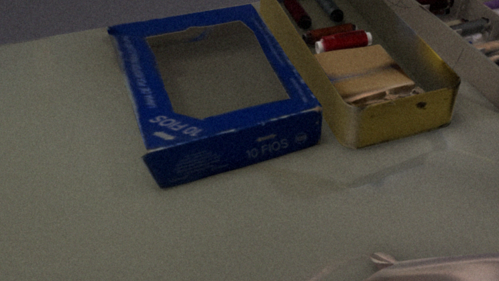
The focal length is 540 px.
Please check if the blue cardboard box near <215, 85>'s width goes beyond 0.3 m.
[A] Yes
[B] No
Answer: [B]
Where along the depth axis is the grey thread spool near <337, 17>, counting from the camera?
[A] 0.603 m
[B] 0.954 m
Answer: [A]
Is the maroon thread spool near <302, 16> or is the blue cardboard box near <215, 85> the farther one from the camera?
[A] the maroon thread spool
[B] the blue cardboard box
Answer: [A]
